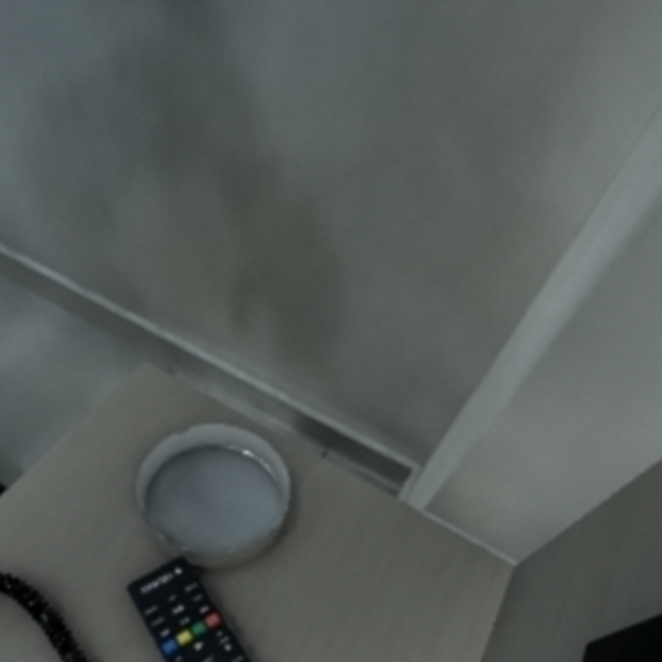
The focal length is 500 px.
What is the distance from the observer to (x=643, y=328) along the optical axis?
262mm

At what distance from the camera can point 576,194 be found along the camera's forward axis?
0.532m

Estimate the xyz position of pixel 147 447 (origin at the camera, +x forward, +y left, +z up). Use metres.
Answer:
(0.394, 0.158, -0.107)

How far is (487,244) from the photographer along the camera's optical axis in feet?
1.924

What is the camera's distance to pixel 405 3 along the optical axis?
1.737ft

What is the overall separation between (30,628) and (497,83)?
0.562 metres

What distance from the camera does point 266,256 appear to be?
2.377ft

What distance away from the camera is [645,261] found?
9.87 inches

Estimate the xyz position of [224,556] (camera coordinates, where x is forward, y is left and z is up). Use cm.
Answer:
(31.2, 7.8, -16.5)

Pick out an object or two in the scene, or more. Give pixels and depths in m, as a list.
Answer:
- ashtray (184, 489): 0.369 m

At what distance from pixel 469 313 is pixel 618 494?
34.6 centimetres

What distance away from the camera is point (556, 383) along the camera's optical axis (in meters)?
0.294

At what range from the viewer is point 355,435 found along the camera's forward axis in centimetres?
81.4

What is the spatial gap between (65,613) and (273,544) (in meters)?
0.157
